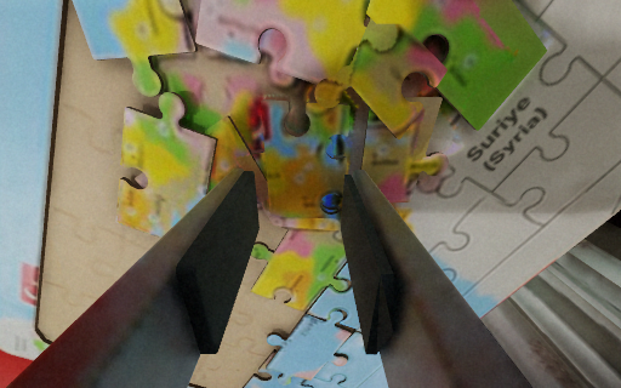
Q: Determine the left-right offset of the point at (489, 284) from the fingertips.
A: Roughly 3.5 inches to the right.
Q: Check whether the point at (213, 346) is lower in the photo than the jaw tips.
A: Yes.
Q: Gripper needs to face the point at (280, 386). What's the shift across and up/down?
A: 0.6 inches to the left and 5.4 inches down in the gripper frame.
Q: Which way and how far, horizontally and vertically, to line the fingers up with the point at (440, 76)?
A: Move 1.7 inches to the right and 1.5 inches up to align with the point at (440, 76).
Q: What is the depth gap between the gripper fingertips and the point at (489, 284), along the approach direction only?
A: 0.5 inches ahead.
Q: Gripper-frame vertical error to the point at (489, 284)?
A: Moving 2.0 inches down aligns it.
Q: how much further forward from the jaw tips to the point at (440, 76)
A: About 0.4 inches.
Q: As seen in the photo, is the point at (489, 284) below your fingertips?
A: Yes.
